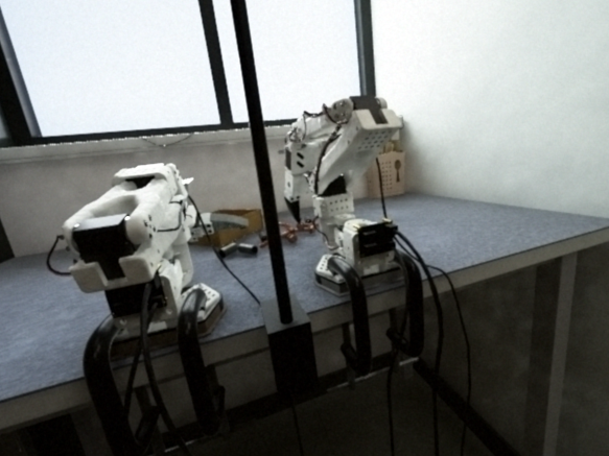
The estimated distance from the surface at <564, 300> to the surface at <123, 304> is 67.8 cm.
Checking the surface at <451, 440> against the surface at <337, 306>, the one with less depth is the surface at <337, 306>.
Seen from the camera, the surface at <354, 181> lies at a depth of 35.9 cm.
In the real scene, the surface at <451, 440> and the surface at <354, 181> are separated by 95.8 cm, point to point.
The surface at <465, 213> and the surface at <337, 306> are 44.3 cm apart.
